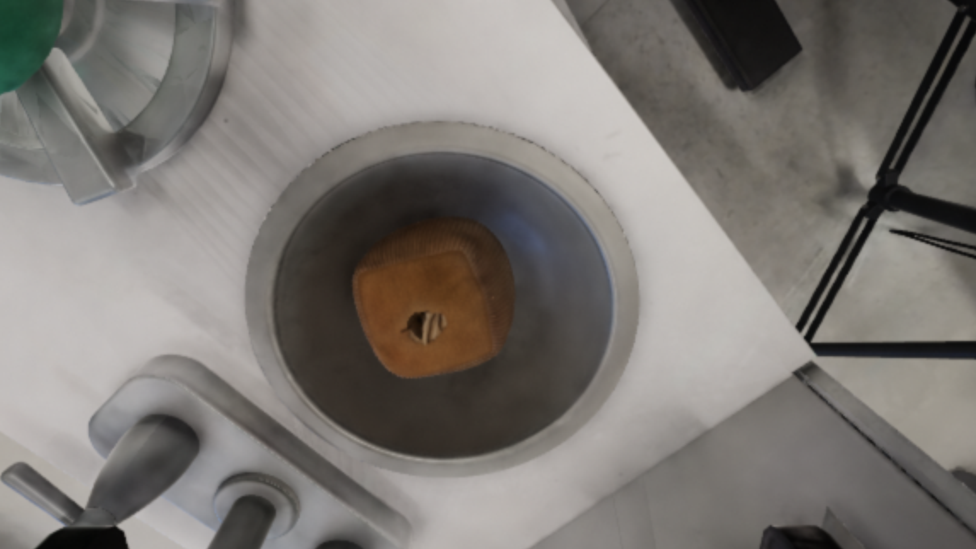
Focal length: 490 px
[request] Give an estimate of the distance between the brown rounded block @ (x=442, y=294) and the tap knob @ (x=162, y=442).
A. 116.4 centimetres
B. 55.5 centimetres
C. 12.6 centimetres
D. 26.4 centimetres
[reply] C. 12.6 centimetres
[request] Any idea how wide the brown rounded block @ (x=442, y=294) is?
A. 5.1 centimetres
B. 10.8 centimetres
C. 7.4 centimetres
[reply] C. 7.4 centimetres
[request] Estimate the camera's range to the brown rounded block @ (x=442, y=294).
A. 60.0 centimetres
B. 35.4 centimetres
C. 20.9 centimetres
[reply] C. 20.9 centimetres
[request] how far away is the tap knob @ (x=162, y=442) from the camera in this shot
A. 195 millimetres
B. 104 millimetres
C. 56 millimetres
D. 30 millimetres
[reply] A. 195 millimetres
